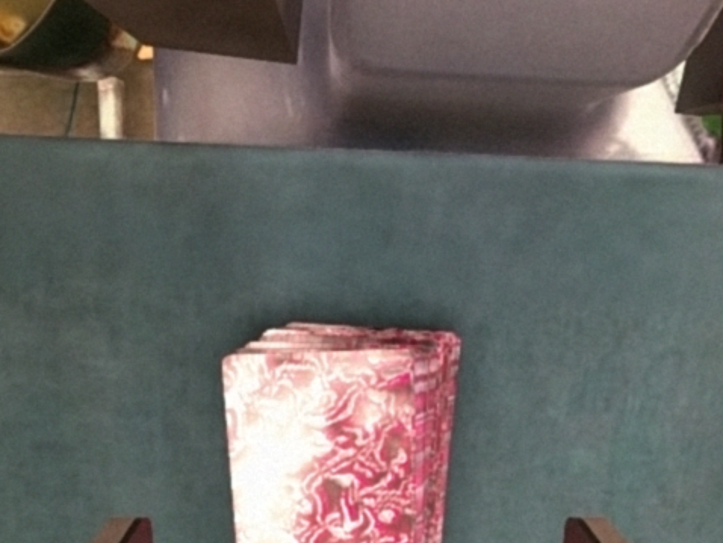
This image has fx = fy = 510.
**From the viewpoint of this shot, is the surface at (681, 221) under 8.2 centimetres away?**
No

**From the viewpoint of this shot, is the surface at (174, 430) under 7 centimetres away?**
No

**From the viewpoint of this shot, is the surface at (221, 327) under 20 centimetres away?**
Yes

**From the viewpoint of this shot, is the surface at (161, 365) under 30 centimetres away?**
Yes

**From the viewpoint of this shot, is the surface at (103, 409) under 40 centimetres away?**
Yes

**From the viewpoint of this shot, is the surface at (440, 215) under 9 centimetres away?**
No

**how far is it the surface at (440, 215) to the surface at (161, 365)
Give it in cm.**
10.7 centimetres

